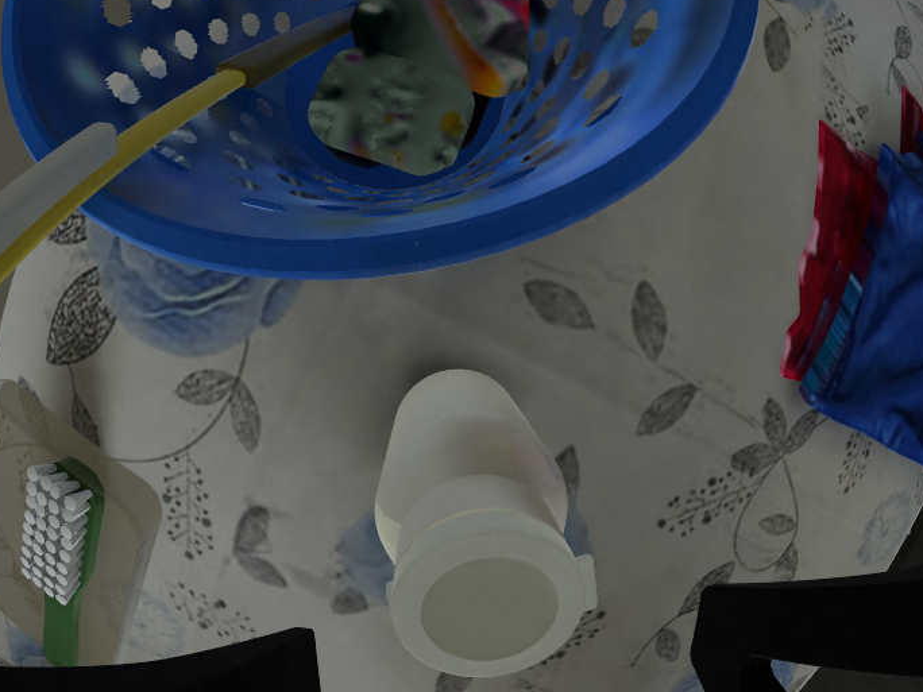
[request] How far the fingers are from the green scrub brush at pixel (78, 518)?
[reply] 18.6 cm
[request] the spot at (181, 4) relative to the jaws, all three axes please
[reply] left 7.9 cm, up 13.7 cm, forward 2.7 cm
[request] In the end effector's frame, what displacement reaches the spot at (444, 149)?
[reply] left 1.0 cm, up 10.0 cm, forward 5.6 cm
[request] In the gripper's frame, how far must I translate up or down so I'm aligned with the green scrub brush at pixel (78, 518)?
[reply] down 2.2 cm
